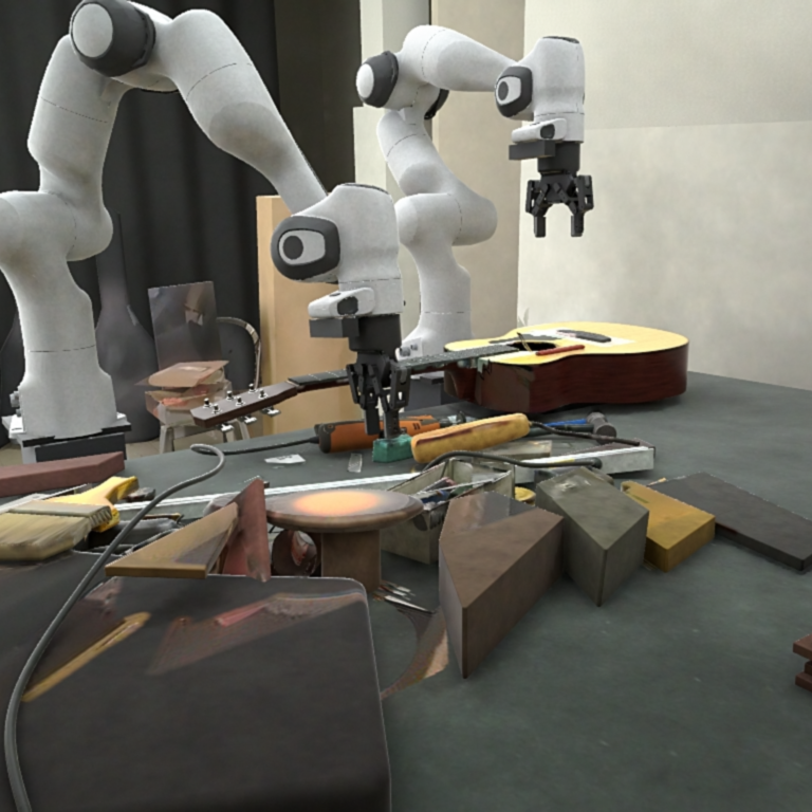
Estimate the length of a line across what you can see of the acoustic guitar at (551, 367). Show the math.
Real span ≈ 44.1 cm
Endpoints: (444, 378), (689, 353)
Span in pixels = √((689 − 444)² + (378 − 353)²) = 246 px
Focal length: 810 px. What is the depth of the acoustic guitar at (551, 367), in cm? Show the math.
Distance from the camera = focal length × real span ÷ span in pixels = 810 × 44.1 ÷ 246 = 145.2 cm
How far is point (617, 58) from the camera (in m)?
1.894
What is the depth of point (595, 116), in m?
1.979
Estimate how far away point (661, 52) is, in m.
1.795
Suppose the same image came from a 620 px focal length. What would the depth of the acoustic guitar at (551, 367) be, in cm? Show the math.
Distance from the camera = focal length × real span ÷ span in pixels = 620 × 44.1 ÷ 246 = 111.1 cm
